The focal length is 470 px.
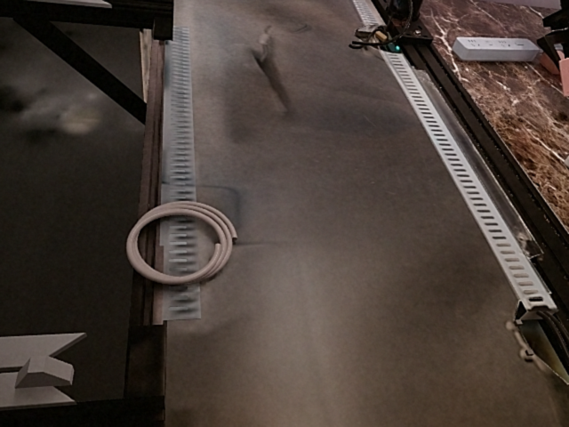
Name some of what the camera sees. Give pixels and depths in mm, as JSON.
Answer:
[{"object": "blue power strip", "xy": [484, 46], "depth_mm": 884}]

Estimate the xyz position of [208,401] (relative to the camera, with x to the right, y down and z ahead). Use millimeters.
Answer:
(-61, 152, 381)

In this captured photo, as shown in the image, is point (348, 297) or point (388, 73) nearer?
point (348, 297)

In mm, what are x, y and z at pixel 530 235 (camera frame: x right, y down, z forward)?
(303, 27, 582)

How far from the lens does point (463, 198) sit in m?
0.609

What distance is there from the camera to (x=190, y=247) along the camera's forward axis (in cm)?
48.3

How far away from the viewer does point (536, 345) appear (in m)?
0.510

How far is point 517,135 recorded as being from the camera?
74.2 centimetres

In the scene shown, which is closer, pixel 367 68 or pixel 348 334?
pixel 348 334

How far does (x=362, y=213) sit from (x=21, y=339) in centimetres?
36.7

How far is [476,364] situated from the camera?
445 millimetres

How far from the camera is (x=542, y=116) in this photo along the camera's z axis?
79.8cm

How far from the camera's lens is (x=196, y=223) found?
506 mm

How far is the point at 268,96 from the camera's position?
696 mm

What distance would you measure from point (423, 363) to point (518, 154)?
416 millimetres

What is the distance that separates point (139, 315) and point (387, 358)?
0.750ft

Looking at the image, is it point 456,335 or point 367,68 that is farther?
point 367,68

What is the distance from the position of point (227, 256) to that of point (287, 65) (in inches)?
16.31
